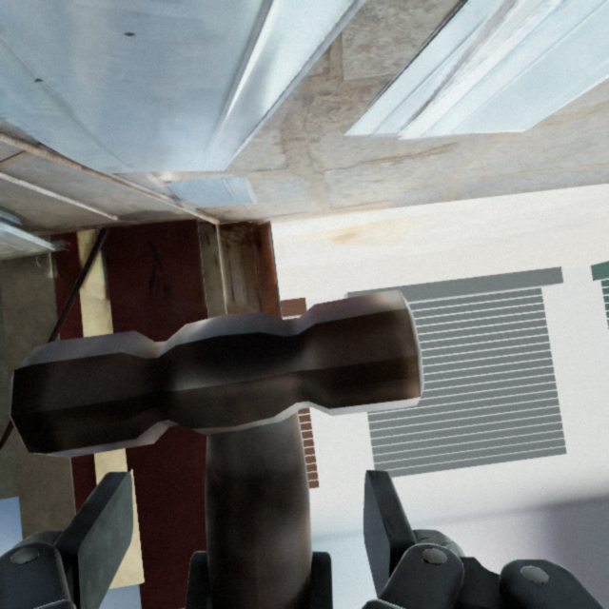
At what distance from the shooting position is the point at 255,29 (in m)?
0.315

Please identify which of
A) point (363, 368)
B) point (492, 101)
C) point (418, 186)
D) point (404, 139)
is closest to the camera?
point (363, 368)

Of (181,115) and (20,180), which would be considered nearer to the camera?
(181,115)

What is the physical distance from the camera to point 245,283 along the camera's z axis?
1821mm

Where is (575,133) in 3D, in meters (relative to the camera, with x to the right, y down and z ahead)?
(0.680, -0.429, 1.324)

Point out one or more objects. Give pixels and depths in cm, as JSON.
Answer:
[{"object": "long thin brown rod", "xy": [28, 147], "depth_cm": 97.0}, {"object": "club hammer", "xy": [361, 365], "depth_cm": 12.4}, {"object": "long metal panel", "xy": [540, 81], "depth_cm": 95.8}, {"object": "flat metal panel", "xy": [207, 195], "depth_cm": 145.3}]

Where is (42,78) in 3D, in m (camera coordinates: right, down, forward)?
(-0.196, -0.169, 0.394)

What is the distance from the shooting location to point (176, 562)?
1623 mm

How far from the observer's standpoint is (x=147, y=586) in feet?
5.273

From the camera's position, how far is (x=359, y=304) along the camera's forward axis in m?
0.134

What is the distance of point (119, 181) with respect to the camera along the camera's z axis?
47.82 inches

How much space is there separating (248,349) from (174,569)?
173.9 cm

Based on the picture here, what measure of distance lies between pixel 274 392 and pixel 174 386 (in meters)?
0.024

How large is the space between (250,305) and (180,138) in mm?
1145

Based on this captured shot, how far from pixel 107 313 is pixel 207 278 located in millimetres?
335

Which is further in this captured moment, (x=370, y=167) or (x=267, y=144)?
(x=370, y=167)

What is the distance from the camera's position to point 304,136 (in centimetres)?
112.3

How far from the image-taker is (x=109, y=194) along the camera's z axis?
4.429ft
